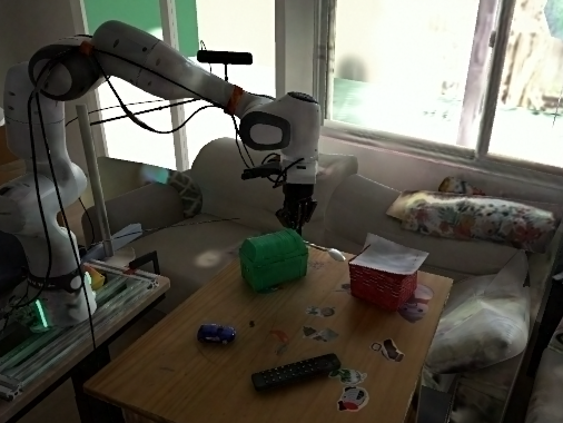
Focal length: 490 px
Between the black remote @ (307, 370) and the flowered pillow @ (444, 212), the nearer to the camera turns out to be the black remote.
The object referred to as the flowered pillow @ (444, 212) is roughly 28.4 in long.
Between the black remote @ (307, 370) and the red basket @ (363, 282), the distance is 9.9 in.
